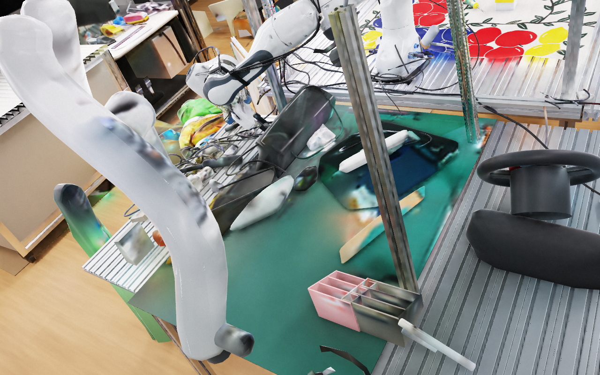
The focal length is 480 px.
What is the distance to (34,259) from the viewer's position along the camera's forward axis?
2894 millimetres

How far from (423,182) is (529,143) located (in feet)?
1.05

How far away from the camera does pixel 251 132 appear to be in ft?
5.83

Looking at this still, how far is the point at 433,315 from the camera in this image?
1.04 m

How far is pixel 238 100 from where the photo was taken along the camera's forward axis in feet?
5.44

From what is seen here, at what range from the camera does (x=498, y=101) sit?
4.827 feet

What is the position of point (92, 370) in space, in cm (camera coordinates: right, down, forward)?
(-94.1, 82.9, 219.4)

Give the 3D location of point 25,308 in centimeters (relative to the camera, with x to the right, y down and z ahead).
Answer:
(-148.9, 65.6, 262.4)

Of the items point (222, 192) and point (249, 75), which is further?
point (222, 192)

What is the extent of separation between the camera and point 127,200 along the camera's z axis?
3.15 meters

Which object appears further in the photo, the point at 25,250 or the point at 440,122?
the point at 25,250

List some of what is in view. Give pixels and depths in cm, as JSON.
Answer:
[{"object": "steering wheel", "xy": [540, 198], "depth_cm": 98.6}, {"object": "long white strip", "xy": [351, 163], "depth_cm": 144.2}, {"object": "tissue", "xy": [321, 135], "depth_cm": 161.4}, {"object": "tan strip", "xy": [361, 237], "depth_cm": 124.3}]

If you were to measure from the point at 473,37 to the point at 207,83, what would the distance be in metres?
1.02

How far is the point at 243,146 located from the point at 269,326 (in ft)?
2.63

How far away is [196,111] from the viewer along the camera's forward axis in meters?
2.36

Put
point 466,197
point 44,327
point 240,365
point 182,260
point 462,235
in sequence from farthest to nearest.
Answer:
point 44,327 → point 240,365 → point 466,197 → point 462,235 → point 182,260

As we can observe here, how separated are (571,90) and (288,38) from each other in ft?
2.73

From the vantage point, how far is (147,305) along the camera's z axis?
49.96 inches
